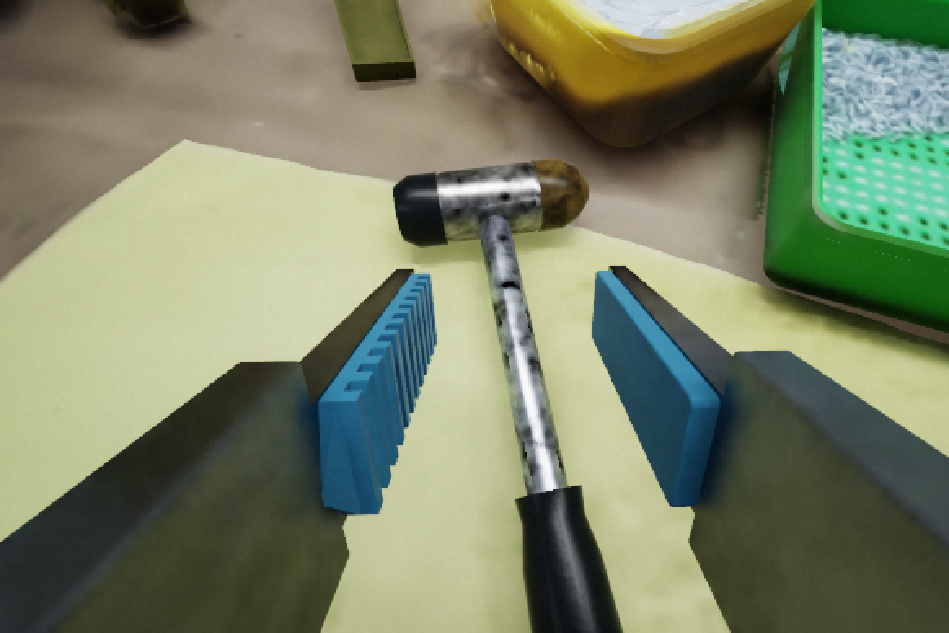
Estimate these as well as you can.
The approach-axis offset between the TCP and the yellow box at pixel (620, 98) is 0.08 metres.
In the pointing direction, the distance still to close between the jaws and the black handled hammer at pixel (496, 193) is 0.05 metres.
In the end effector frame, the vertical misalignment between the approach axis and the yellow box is 0.05 metres up.
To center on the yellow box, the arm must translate right.
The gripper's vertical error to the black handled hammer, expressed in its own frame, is 0.02 metres up.
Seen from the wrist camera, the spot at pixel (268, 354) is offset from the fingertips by 0.08 metres to the left.
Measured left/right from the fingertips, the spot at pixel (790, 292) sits 0.10 metres to the right.
